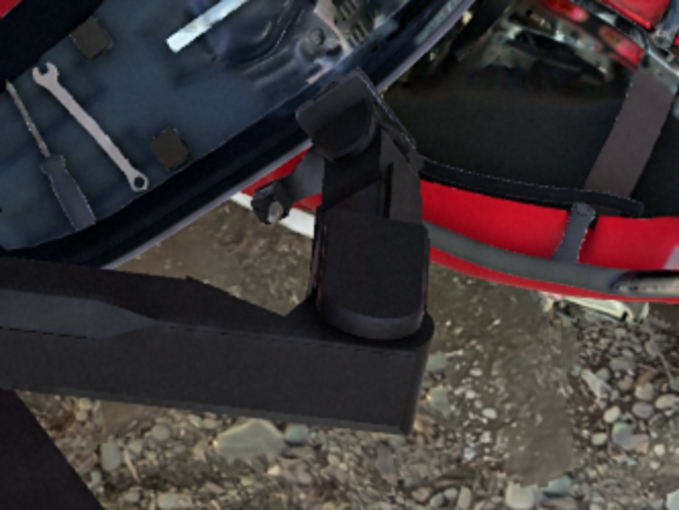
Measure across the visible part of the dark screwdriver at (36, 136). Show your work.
True size ≈ 15.0 cm
Edges: (6, 82), (88, 228)
Apparent size = √((88 - 6)² + (228 - 82)²) = 167 px
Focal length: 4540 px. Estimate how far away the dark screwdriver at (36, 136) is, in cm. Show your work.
Depth = focal length × true size / apparent size = 4540 × 15.0 / 167 = 407.8 cm
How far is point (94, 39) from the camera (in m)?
3.97
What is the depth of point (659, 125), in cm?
392.2
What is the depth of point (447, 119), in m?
4.00
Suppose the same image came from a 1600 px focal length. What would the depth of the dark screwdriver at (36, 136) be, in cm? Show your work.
Depth = focal length × true size / apparent size = 1600 × 15.0 / 167 = 143.7 cm
